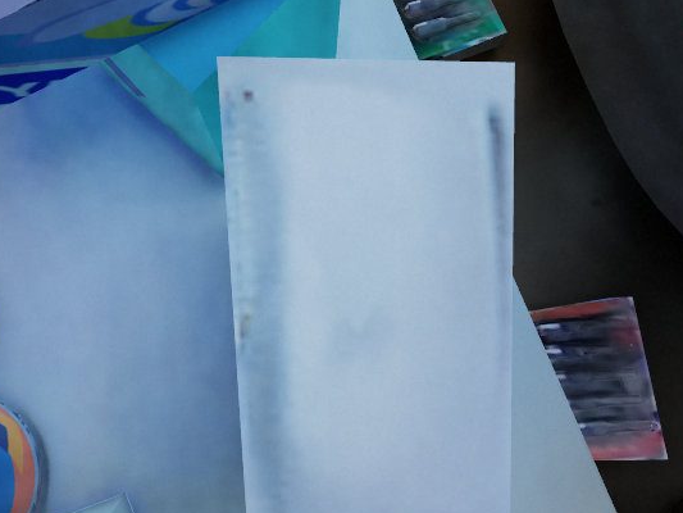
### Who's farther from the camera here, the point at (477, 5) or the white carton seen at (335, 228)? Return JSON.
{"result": "point at (477, 5)"}

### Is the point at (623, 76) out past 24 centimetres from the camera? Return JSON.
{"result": true}

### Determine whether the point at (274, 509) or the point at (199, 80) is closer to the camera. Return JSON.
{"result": "point at (274, 509)"}

